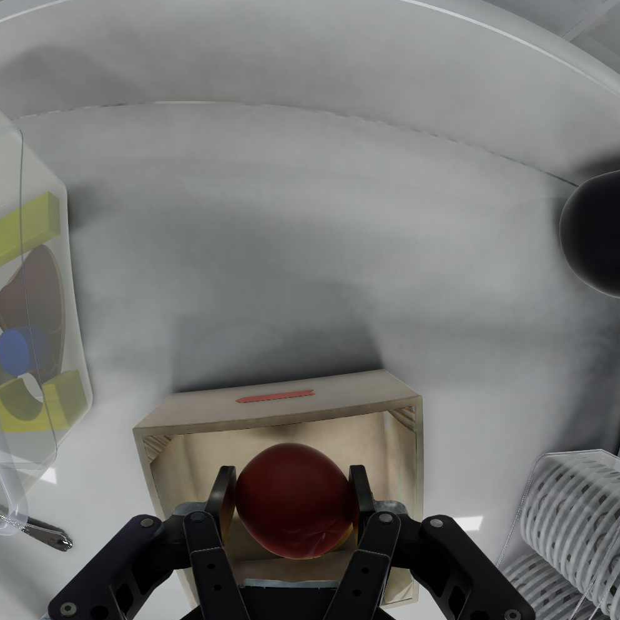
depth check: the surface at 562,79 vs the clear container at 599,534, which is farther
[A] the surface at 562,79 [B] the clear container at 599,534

[B]

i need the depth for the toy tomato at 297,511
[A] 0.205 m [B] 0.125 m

[B]

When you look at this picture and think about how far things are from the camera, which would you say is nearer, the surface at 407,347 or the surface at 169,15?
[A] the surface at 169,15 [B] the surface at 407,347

[A]

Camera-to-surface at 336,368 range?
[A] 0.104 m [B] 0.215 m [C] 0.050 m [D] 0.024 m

[B]

